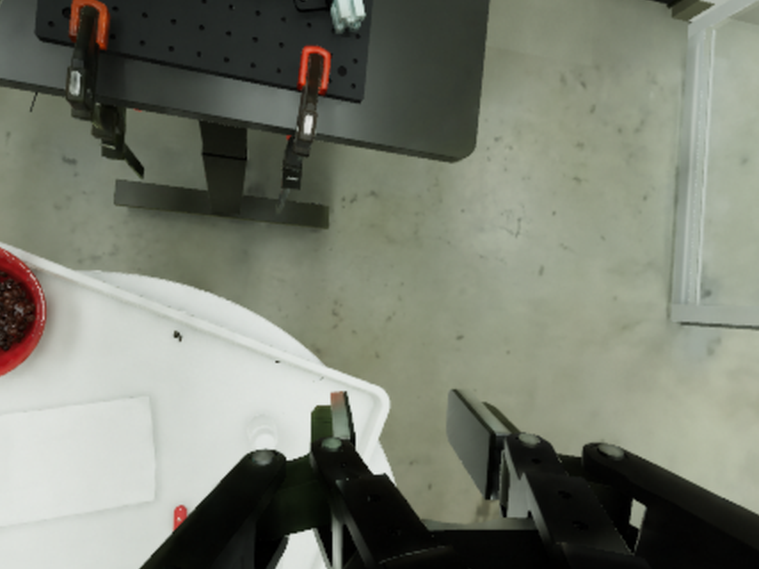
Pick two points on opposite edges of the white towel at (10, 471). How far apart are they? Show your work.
True size ≈ 14.1 cm
Edge pixels: (3, 414), (17, 524)
Apparent size = sqrt((17 - 3)^2 + (524 - 414)^2) = 111 px
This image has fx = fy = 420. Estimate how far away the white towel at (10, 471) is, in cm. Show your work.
Depth = focal length * true size / apparent size = 420 * 14.1 / 111 = 53.4 cm
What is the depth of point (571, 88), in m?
1.523
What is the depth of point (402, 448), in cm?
142.2
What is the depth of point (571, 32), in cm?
151.8
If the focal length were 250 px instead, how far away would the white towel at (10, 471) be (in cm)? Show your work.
Depth = focal length * true size / apparent size = 250 * 14.1 / 111 = 31.8 cm
